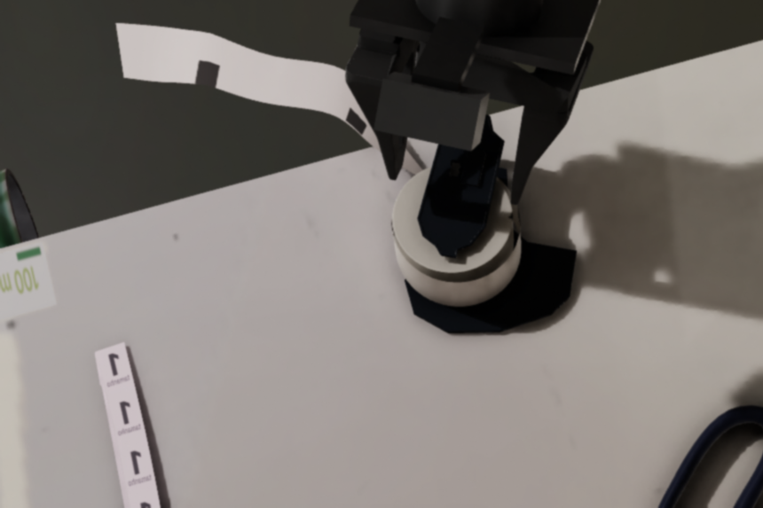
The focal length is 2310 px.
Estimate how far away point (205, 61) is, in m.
1.192
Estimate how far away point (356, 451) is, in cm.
110.6
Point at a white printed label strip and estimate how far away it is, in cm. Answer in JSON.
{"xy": [130, 457], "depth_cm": 110.3}
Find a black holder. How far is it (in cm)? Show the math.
Location: (470, 237)
Edge pixels: (437, 147), (514, 327)
Span in pixels = sqrt((514 - 437)^2 + (327 - 147)^2) = 196 px
True span ≈ 9.6 cm
Depth = focal length * true span / span in pixels = 2310 * 9.6 / 196 = 113.1 cm
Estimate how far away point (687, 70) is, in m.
1.185
